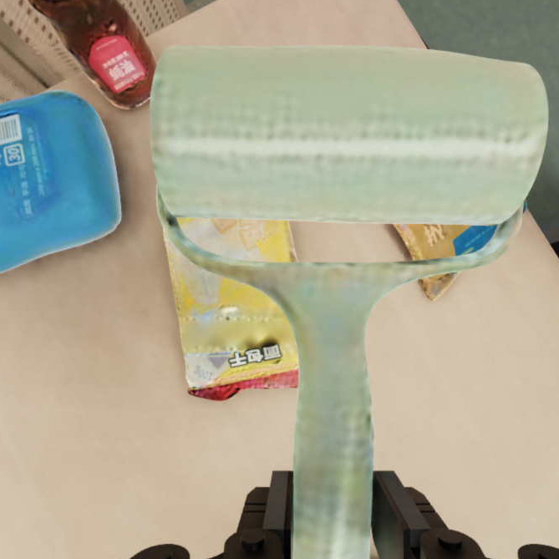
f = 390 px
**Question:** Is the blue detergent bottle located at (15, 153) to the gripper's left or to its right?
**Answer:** Left.

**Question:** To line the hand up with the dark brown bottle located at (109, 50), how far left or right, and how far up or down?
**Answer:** Left 154 millimeters, then up 261 millimeters.

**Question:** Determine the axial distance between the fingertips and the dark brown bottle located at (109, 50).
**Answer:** 166 millimeters.

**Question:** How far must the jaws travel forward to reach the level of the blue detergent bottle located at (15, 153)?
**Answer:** 156 millimeters.

